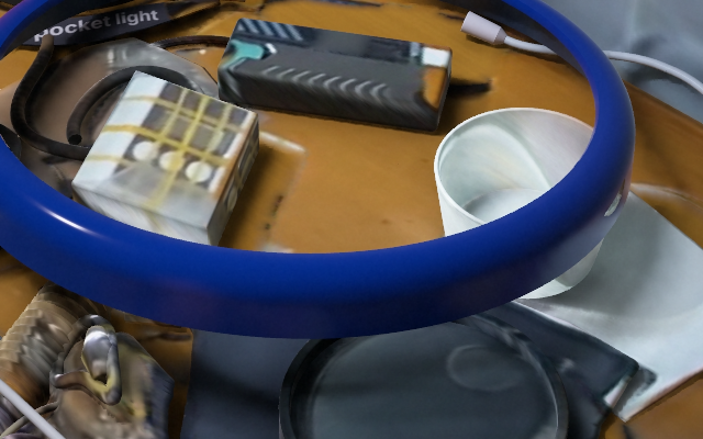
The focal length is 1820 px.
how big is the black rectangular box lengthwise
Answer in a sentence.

In real life, the black rectangular box is about 9.0 centimeters long.

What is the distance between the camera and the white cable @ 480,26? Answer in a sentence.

The depth of the white cable @ 480,26 is 74.3 centimeters.

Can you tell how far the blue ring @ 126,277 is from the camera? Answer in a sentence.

From where the picture was taken, the blue ring @ 126,277 is about 57.1 centimeters away.

